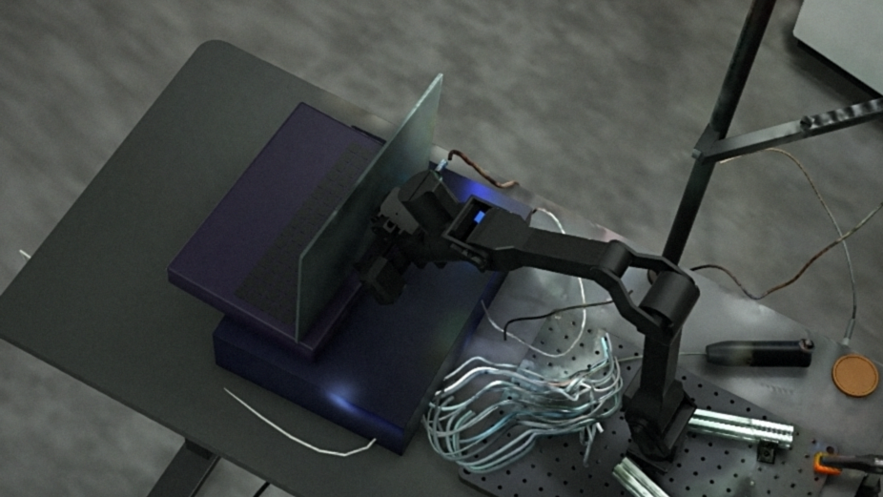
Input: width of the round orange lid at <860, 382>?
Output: The width across the round orange lid at <860, 382> works out to 0.07 m.
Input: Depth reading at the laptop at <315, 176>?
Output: In camera coordinates, the laptop at <315, 176> has a depth of 2.65 m.
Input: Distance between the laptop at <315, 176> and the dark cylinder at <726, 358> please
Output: The direct distance between the laptop at <315, 176> and the dark cylinder at <726, 358> works out to 0.64 m.
